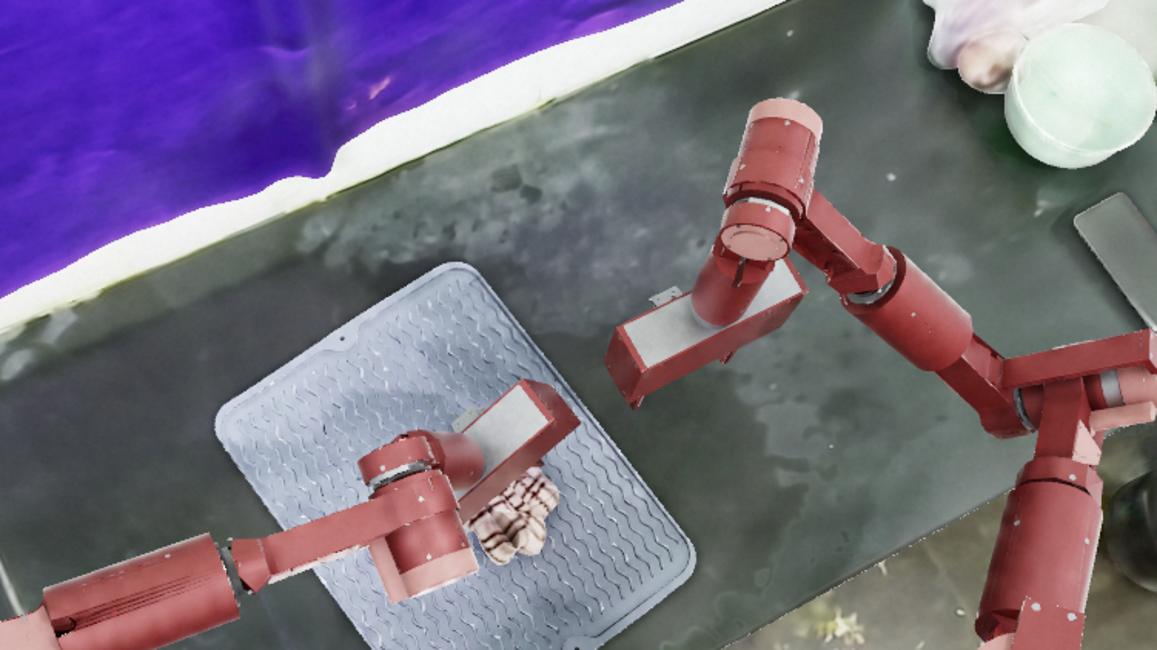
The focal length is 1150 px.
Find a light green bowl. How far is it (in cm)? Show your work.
Location: (1110, 97)
Edges: (1009, 127), (1143, 60)
Span in pixels = sqrt((1143 - 1009)^2 + (127 - 60)^2) = 150 px
True span ≈ 15.7 cm
Distance = focal length * true span / span in pixels = 1150 * 15.7 / 150 = 120.4 cm
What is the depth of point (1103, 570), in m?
2.016
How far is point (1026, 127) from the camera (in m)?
1.208
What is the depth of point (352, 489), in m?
1.094
